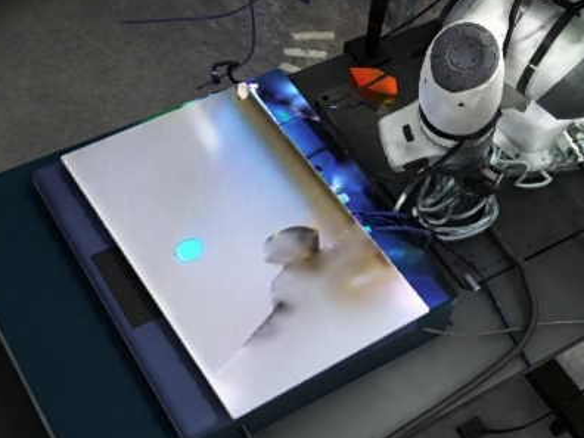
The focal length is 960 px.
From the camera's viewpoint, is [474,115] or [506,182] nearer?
[474,115]

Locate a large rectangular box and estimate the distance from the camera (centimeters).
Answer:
[211,223], 111.6 centimeters

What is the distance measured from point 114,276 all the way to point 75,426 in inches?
6.86

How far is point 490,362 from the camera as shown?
118.5 cm

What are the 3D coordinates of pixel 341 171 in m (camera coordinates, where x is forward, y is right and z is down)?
(1.234, 0.063, -0.060)

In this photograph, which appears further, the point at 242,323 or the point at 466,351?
the point at 466,351

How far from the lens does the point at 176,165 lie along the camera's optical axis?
1164mm

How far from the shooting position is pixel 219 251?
1093mm

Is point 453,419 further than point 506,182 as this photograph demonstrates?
Yes

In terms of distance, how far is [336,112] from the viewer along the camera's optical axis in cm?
140.5

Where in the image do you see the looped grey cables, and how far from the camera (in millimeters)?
(443,188), 1299 millimeters

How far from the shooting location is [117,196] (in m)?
1.131

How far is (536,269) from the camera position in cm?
127.5

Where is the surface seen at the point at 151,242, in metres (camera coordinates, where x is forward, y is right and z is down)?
(1.095, -0.158, 0.027)

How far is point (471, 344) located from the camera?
1.199 metres

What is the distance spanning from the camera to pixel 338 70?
4.841 ft

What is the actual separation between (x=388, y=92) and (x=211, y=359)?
0.565 metres

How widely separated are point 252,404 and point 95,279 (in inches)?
9.48

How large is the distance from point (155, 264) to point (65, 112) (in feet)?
4.576
